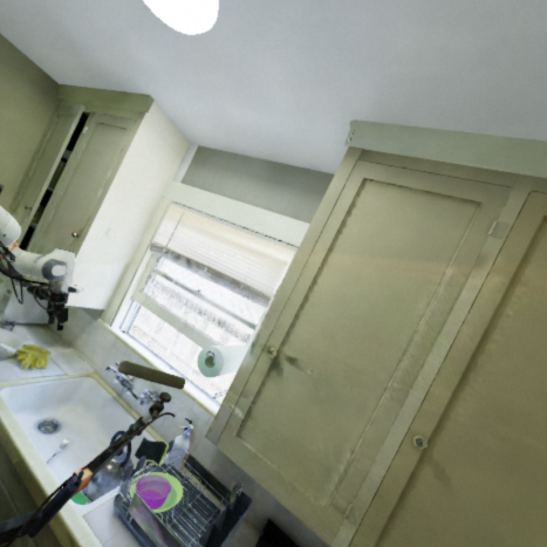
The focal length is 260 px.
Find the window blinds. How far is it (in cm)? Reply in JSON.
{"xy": [184, 231], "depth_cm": 153.7}
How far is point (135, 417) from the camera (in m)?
1.402
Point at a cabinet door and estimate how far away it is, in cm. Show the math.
Position in the image: (368, 246)
Edge pixels: (271, 495), (435, 174)
Span in pixels = √((435 − 271)² + (495 − 174)²) = 360 px
True span ≈ 108.1 cm
Distance = focal length × true span / span in pixels = 260 × 108.1 / 360 = 78.1 cm
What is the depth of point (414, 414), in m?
0.689
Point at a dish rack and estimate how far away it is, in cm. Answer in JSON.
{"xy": [191, 521], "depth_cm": 93.8}
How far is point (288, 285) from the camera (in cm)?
89.2
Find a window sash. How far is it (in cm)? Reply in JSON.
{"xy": [151, 303], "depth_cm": 161.1}
